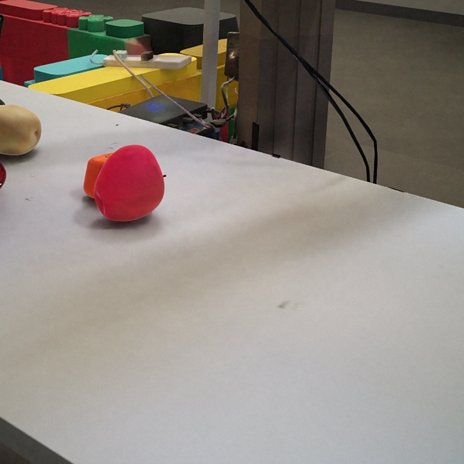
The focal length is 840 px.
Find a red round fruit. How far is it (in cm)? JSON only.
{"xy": [125, 186], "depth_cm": 89.3}
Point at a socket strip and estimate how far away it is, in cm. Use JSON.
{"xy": [153, 63], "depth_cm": 243.9}
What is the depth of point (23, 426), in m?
0.603
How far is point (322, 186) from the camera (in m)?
1.046
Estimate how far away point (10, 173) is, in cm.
106.8
